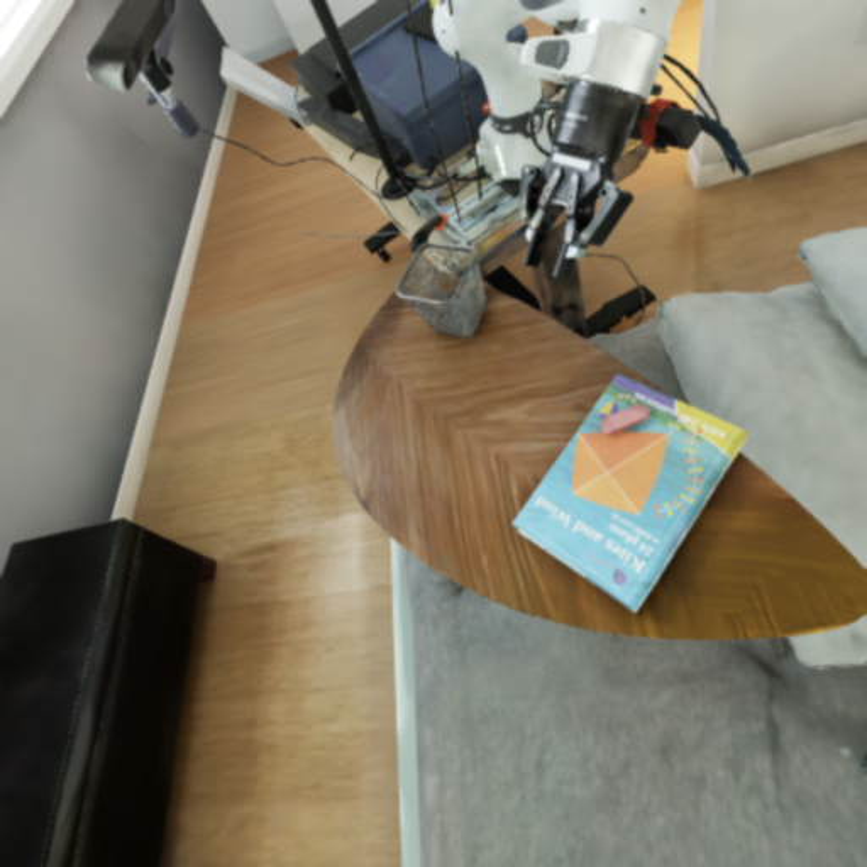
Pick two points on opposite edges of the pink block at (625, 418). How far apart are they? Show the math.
Real span ≈ 5.8 cm
Edges: (601, 428), (648, 409)
Span in pixels = √((648 - 601)² + (428 - 409)²) = 51 px
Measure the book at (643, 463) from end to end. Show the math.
Real span ≈ 23.6 cm
Edges: (572, 570), (684, 403)
Span in pixels = √((684 - 572)² + (570 - 403)²) = 201 px
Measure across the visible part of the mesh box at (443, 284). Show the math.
Real span ≈ 13.7 cm
Edges: (408, 266), (487, 306)
Span in pixels = √((487 - 408)² + (306 - 266)²) = 89 px
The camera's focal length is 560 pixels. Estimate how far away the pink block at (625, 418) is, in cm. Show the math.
Distance from the camera = focal length · real span / span in pixels = 560 · 5.8 / 51 = 63.7 cm
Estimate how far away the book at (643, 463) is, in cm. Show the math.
Distance from the camera = focal length · real span / span in pixels = 560 · 23.6 / 201 = 65.8 cm
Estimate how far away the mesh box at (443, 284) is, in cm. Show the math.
Distance from the camera = focal length · real span / span in pixels = 560 · 13.7 / 89 = 86.2 cm
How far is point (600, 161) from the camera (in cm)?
55.7
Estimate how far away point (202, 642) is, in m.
1.877
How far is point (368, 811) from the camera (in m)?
1.475
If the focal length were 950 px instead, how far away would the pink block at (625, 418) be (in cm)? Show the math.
Distance from the camera = focal length · real span / span in pixels = 950 · 5.8 / 51 = 108.0 cm
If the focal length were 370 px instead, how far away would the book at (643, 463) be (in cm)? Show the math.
Distance from the camera = focal length · real span / span in pixels = 370 · 23.6 / 201 = 43.4 cm
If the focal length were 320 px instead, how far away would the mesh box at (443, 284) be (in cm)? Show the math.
Distance from the camera = focal length · real span / span in pixels = 320 · 13.7 / 89 = 49.3 cm
